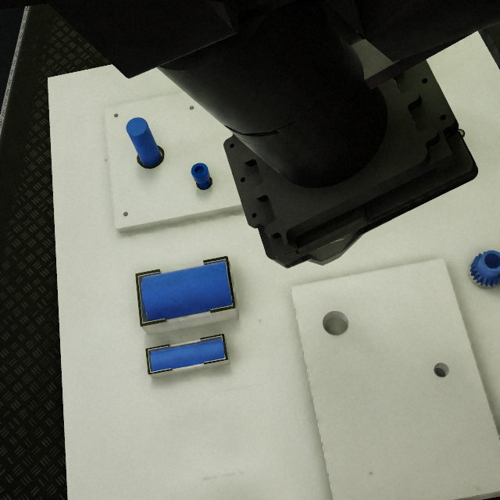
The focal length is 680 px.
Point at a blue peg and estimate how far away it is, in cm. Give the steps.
Position in the image: (146, 139)
Edges: (134, 146), (152, 137)
Apparent span = √((152 − 134)² + (146 − 137)²) = 20 px
True span ≈ 1.5 cm
Depth = focal length × true span ÷ apparent span = 680 × 1.5 ÷ 20 = 51.0 cm
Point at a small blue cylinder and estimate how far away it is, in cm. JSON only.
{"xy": [201, 175], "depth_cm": 48.7}
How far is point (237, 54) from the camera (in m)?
0.201
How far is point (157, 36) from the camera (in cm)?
17.6
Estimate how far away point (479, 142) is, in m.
0.504
